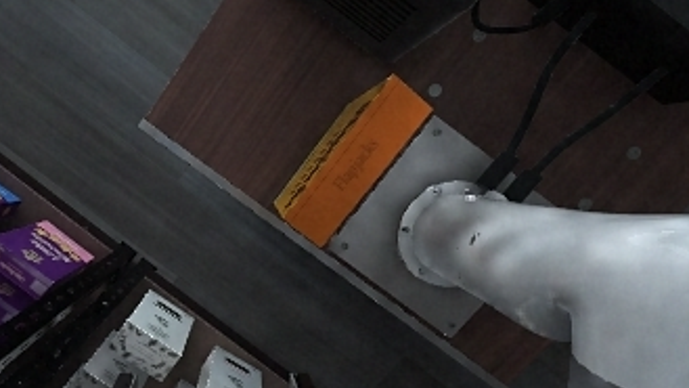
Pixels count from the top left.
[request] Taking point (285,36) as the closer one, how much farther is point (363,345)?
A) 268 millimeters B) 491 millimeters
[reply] B)
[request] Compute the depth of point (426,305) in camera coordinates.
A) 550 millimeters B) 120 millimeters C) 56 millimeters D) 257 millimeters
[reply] A)
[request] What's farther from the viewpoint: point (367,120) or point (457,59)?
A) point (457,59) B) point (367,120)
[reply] A)
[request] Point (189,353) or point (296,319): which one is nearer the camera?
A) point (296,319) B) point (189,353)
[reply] B)
